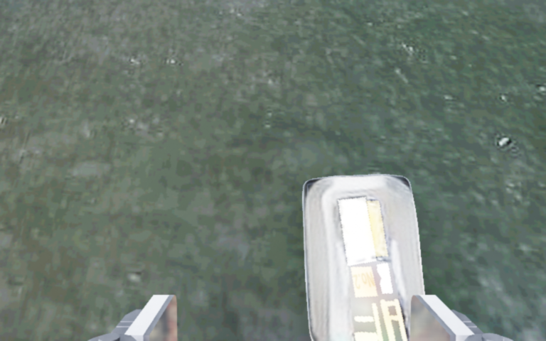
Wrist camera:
[request] How far is the point at <202, 7> from me, looking through this camera?
[reply] 30.7 cm
[request] depth of the point at <104, 23>
[reply] 30.5 cm
[request] Give the depth of the point at <512, 48> relative to the camera.
[reply] 29.1 cm
[request] How much distance separates the camera from the point at <29, 36>?
[reply] 30.3 cm
